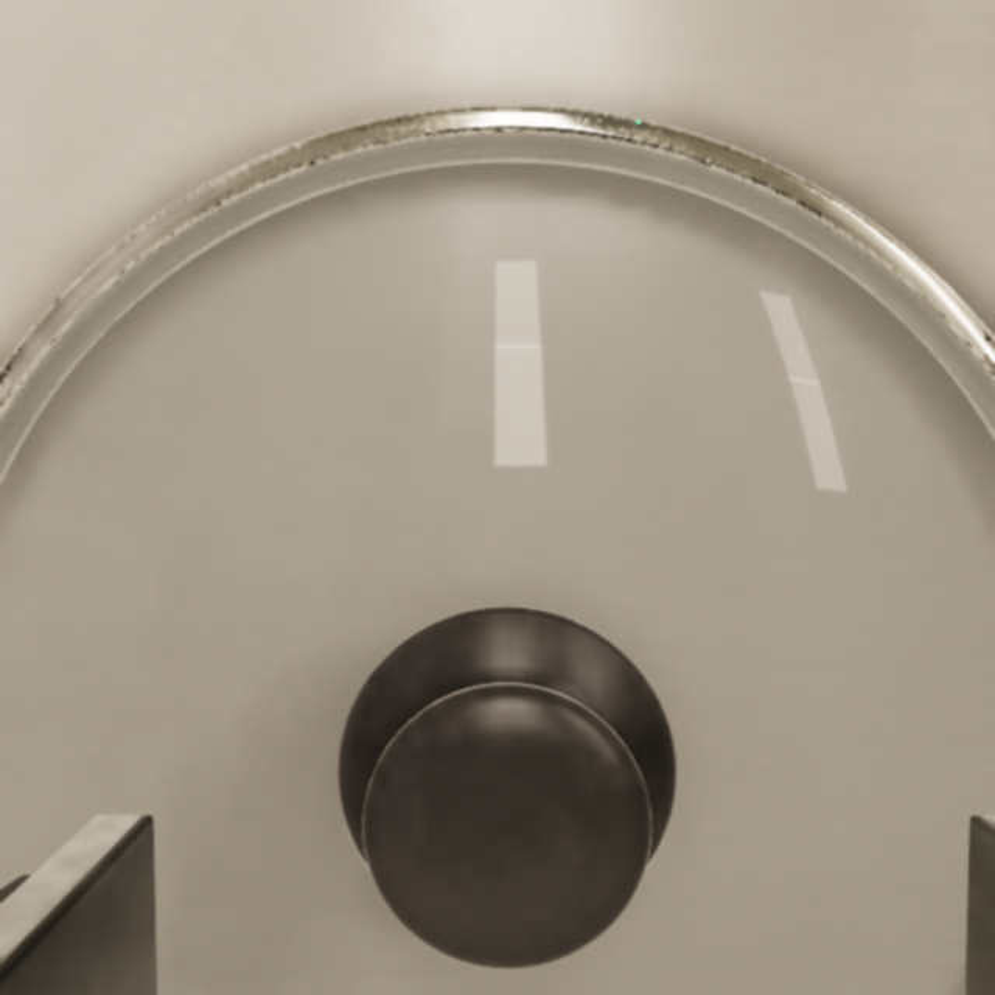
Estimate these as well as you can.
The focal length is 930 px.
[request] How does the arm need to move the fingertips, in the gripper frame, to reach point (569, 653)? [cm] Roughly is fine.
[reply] Right 1 centimetre, up 1 centimetre, forward 5 centimetres
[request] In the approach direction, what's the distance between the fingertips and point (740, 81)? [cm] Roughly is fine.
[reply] ~8 centimetres
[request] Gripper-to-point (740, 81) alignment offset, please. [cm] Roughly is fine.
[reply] Right 4 centimetres, up 12 centimetres
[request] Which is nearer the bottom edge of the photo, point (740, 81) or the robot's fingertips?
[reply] The robot's fingertips
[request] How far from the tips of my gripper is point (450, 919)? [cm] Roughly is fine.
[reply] ~3 centimetres
